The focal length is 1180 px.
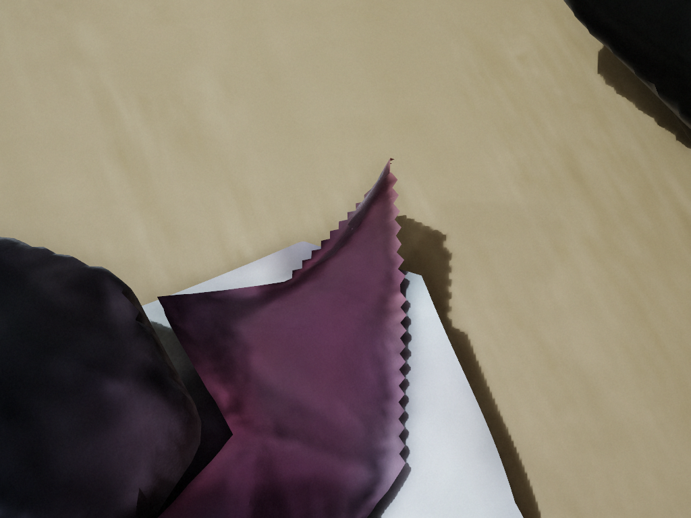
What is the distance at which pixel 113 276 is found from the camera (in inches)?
10.30

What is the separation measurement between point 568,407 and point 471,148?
0.08 m

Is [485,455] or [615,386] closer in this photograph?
[485,455]

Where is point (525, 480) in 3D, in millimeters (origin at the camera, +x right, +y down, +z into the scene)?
(43, 52, 278)

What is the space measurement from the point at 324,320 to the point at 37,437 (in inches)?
2.73

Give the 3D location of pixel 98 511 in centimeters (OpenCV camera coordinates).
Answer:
(-5.1, 5.2, 24.0)

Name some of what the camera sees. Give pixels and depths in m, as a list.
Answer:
- maroon cloth (316, 326): 0.270 m

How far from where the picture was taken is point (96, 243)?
0.31m

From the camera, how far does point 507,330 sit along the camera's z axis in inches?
11.86

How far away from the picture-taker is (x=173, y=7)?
364mm

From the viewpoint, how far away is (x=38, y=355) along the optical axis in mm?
245

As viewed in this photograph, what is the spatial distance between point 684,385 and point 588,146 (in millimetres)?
78

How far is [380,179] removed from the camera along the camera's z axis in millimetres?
291

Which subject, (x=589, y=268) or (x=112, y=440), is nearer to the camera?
(x=112, y=440)

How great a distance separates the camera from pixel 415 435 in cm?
26.0

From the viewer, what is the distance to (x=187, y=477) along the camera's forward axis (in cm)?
26.7

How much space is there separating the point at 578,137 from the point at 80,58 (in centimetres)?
14.9

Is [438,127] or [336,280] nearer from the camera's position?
[336,280]
